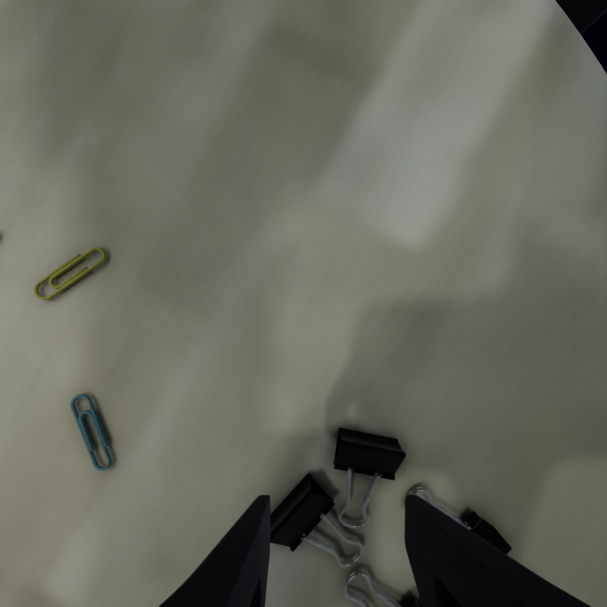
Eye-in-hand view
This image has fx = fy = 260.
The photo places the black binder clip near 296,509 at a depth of 10.0cm.
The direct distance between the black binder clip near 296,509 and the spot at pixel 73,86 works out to 19.6cm.
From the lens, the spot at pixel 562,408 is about 11.3cm away.
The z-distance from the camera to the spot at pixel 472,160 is 11.2cm.
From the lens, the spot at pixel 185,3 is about 10.8cm away.
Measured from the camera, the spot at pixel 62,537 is 10.9cm away.
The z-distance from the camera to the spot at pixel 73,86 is 10.8cm.
